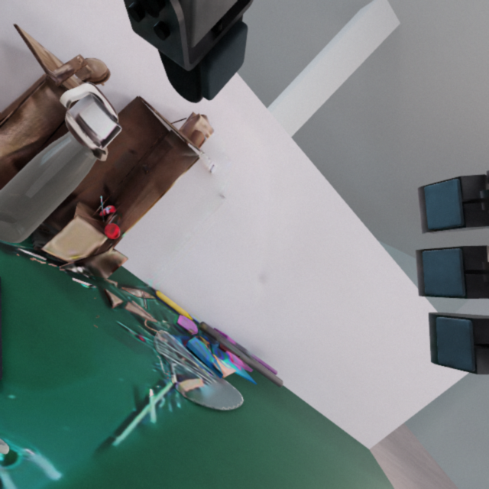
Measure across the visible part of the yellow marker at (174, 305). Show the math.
Real span ≈ 10.8 cm
Endpoints: (155, 291), (192, 319)
Span in the image = √((192 − 155)² + (319 − 291)²) = 46 px
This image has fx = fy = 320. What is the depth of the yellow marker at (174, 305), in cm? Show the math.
Depth = focal length × real span ÷ span in the image = 320 × 10.8 ÷ 46 = 75.1 cm
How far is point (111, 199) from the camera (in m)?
0.594
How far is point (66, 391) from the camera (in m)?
0.333
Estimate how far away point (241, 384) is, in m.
0.673
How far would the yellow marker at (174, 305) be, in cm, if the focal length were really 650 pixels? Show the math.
Depth = focal length × real span ÷ span in the image = 650 × 10.8 ÷ 46 = 152.6 cm
